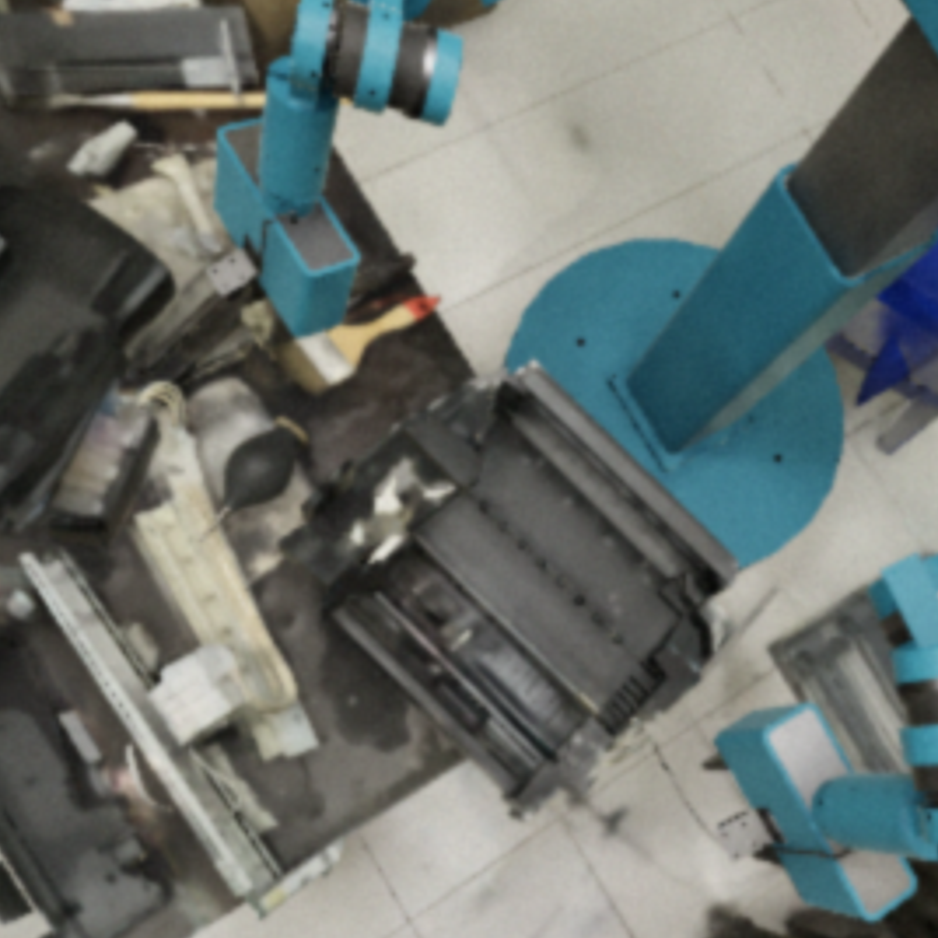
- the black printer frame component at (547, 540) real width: 0.374 meters
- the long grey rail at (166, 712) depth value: 0.836 meters
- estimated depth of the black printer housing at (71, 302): 0.894 meters
